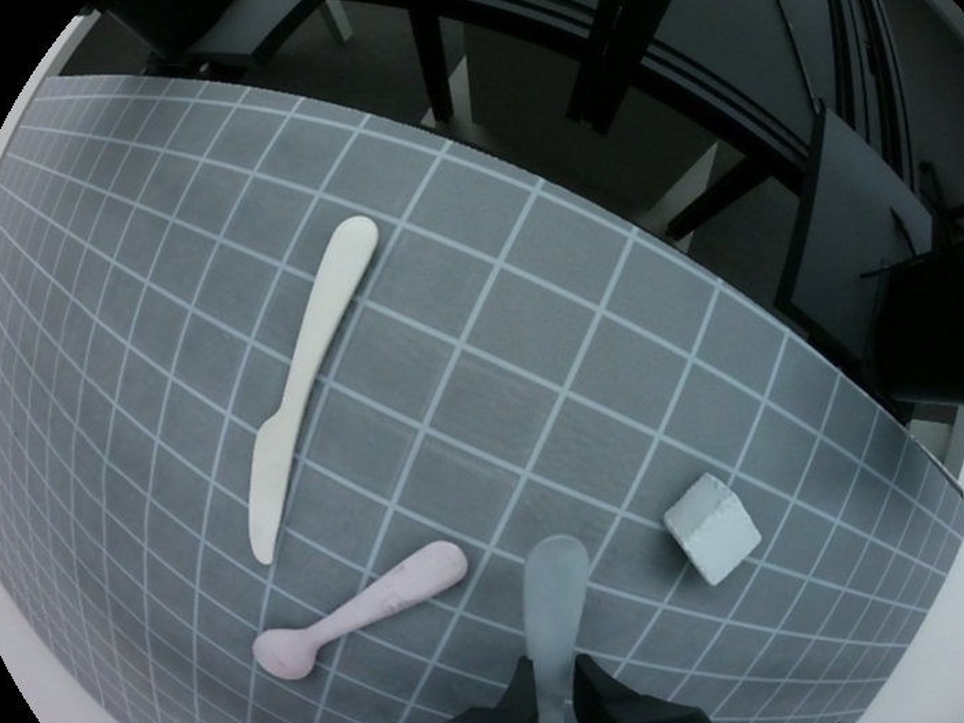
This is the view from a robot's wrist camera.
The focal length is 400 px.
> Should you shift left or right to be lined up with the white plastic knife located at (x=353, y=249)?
Left, as far as I can tell.
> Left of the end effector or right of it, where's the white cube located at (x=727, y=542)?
Looks like right.
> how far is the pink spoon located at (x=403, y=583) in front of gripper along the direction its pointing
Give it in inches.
Approximately 1.3 inches.
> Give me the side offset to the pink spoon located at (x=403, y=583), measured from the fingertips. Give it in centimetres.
Around 6.4 centimetres left.
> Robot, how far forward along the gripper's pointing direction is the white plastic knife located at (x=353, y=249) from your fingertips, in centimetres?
I'd say 1.2 centimetres.
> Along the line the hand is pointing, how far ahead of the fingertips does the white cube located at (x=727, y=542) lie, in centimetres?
About 1.6 centimetres, forward only.
